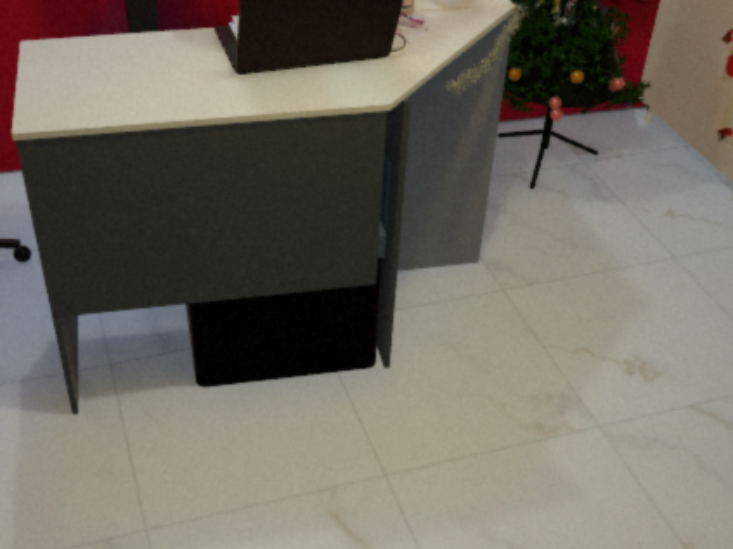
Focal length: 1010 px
Estimate the true distance between the spot at <243, 73> and the spot at <555, 44>. Give it in m. Leave out the unit.

1.26

How far off is the artificial decorated tree at <567, 38> from the laptop at <312, 12> in m? Leave out the unit.

1.25

Need depth of the laptop at <312, 12> from the camera. Give it in m. Leave out the unit.

2.15

How far does the camera sit from the spot at <555, 44> in m? Leave out the unit.

3.15

depth check: the spot at <243, 73> vs the artificial decorated tree at <567, 38>, which is farther

artificial decorated tree at <567, 38>

What's the camera depth reading for the spot at <607, 96> in m? Leave out the unit.

3.25

I want the one farther from the camera, the spot at <340, 9> or the spot at <583, 56>.

spot at <583, 56>

